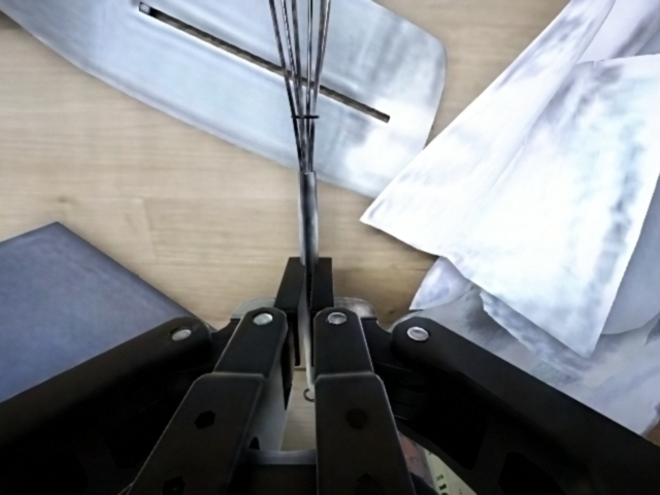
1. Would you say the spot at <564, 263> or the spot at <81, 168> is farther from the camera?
The spot at <81, 168>
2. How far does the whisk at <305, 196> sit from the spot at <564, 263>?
About 3.4 inches
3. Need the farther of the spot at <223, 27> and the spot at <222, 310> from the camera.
The spot at <222, 310>
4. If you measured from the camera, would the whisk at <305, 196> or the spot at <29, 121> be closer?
The whisk at <305, 196>
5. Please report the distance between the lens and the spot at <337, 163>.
About 4.9 inches
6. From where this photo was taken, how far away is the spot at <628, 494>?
About 1.5 inches
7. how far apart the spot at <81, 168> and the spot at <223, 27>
About 3.4 inches
